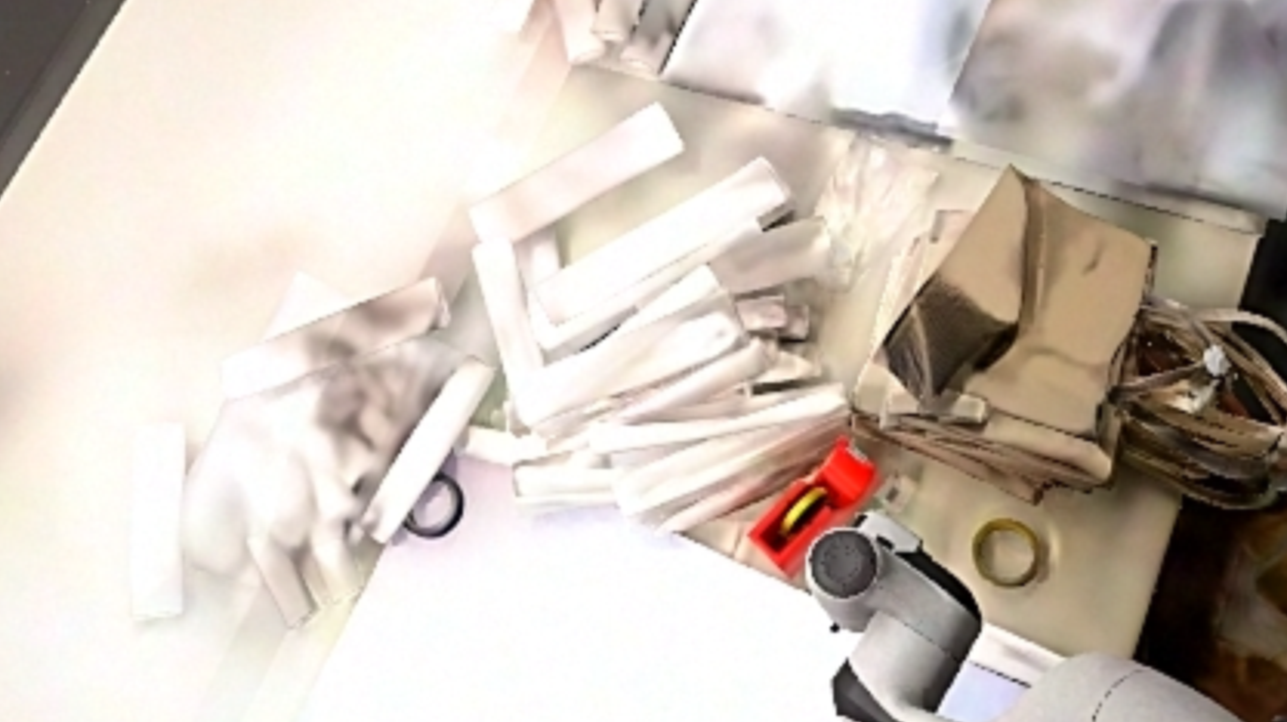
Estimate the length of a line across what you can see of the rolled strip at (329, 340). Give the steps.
Real size ≈ 39.1 cm
Edges: (222, 380), (443, 299)
Size in the image = √((443 − 222)² + (380 − 299)²) = 235 px
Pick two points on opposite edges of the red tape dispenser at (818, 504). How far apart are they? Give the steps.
Real size ≈ 19.5 cm
Edges: (768, 557), (865, 456)
Size in the image = √((865 − 768)² + (557 − 456)²) = 140 px
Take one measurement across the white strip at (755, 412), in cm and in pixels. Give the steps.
Real size ≈ 37.5 cm
Edges: (589, 440), (848, 397)
Size in the image = √((848 − 589)² + (440 − 397)²) = 263 px
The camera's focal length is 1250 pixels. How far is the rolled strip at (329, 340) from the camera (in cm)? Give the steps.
Depth = focal length × real size / size in the image = 1250 × 39.1 / 235 = 208.0 cm
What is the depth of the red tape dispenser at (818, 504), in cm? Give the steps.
Depth = focal length × real size / size in the image = 1250 × 19.5 / 140 = 174.1 cm
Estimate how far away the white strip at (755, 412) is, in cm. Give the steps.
Depth = focal length × real size / size in the image = 1250 × 37.5 / 263 = 178.2 cm
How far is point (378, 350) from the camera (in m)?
2.037
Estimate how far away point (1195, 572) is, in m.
1.999
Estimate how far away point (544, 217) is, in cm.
204.4
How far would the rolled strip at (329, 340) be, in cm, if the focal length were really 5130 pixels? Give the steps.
Depth = focal length × real size / size in the image = 5130 × 39.1 / 235 = 853.5 cm
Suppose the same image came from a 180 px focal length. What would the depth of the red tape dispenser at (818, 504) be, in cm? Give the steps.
Depth = focal length × real size / size in the image = 180 × 19.5 / 140 = 25.1 cm
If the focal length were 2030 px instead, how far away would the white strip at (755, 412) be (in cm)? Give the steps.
Depth = focal length × real size / size in the image = 2030 × 37.5 / 263 = 289.4 cm
